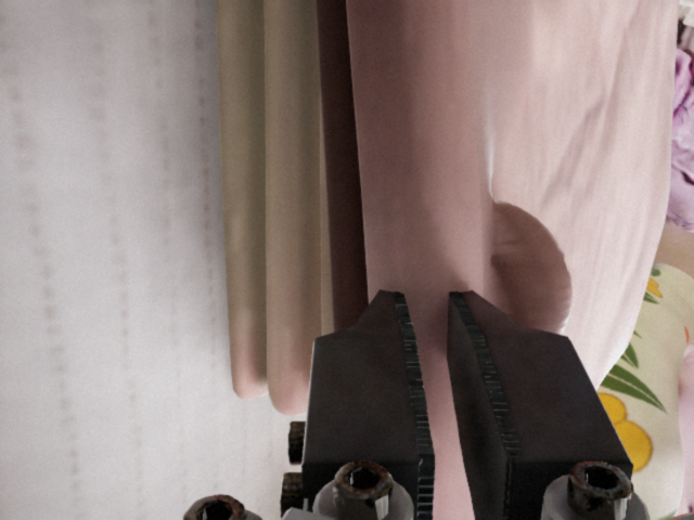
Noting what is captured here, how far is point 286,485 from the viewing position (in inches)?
3.15

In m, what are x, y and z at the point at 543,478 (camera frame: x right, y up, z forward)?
(0.020, -0.022, 0.073)

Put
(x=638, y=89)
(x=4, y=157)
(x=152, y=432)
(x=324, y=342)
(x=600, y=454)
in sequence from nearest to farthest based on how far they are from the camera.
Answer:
(x=600, y=454) → (x=324, y=342) → (x=4, y=157) → (x=152, y=432) → (x=638, y=89)

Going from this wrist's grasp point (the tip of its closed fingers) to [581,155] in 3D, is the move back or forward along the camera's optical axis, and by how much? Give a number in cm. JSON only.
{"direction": "forward", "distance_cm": 7.0}

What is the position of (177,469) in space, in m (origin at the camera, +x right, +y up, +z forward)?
(-0.038, -0.047, 0.159)

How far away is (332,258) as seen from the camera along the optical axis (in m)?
0.137

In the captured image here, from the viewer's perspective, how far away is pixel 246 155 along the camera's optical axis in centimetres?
14.9

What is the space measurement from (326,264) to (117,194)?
45mm

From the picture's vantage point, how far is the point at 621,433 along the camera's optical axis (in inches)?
35.36

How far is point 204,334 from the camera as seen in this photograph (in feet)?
0.518

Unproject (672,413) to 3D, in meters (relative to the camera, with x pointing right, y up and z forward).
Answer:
(0.457, -0.215, 1.003)

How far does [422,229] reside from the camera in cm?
11.5

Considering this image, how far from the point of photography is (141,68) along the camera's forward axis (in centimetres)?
12.7

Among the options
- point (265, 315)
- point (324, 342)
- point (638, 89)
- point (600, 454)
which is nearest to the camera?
point (600, 454)

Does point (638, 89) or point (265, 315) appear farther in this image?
point (638, 89)

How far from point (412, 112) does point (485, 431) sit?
50mm

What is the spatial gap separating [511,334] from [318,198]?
6.7 centimetres

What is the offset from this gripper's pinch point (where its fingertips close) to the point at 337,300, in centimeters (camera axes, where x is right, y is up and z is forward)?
(-1.5, -0.2, 0.6)

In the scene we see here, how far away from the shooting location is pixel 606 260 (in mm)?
257

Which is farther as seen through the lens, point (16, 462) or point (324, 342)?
point (16, 462)

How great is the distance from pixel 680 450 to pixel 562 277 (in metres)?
0.902

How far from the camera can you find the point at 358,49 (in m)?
0.113

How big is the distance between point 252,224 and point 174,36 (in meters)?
0.043

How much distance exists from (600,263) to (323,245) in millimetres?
134

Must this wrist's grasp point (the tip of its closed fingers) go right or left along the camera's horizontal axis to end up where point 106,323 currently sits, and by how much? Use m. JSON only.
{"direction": "left", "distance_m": 0.058}

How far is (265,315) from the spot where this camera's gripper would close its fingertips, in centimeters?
5.0

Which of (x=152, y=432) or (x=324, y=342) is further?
(x=152, y=432)
